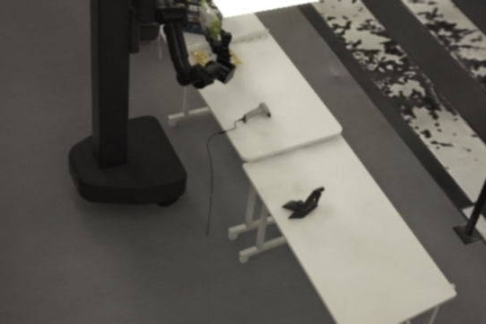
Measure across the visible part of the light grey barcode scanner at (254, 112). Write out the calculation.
Physical span ≈ 14.0 cm
Opposite edges: (243, 115), (269, 109)
Span in pixels = √((269 - 243)² + (115 - 109)²) = 27 px
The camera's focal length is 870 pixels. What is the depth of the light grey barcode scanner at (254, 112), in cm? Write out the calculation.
Depth = focal length · physical span / span in pixels = 870 · 14.0 / 27 = 451.1 cm
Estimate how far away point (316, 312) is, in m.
4.69
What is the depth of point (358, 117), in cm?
585.7
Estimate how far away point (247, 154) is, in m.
4.40
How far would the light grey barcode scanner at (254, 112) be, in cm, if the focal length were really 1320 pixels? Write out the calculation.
Depth = focal length · physical span / span in pixels = 1320 · 14.0 / 27 = 684.4 cm
